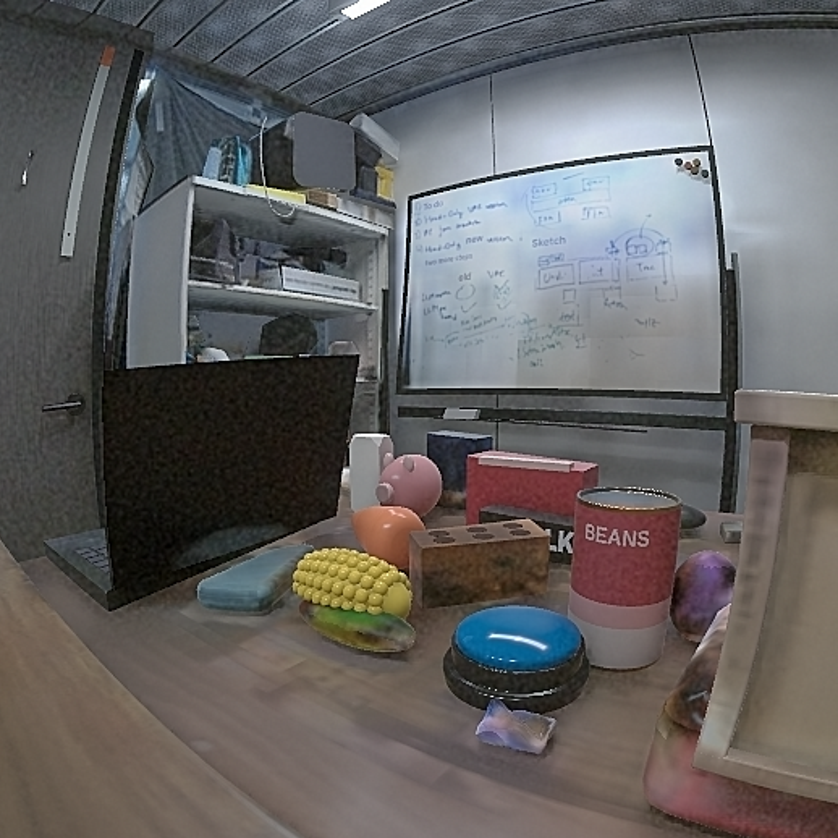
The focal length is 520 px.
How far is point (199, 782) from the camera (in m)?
0.098
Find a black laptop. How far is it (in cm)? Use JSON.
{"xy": [228, 465], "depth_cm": 42.7}
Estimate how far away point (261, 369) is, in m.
0.424
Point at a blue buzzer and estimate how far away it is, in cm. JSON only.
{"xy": [508, 647], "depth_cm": 25.7}
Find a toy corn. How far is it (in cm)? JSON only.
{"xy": [376, 618], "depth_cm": 31.4}
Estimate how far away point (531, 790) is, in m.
0.190
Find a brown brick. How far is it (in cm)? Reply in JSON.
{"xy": [486, 547], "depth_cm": 39.5}
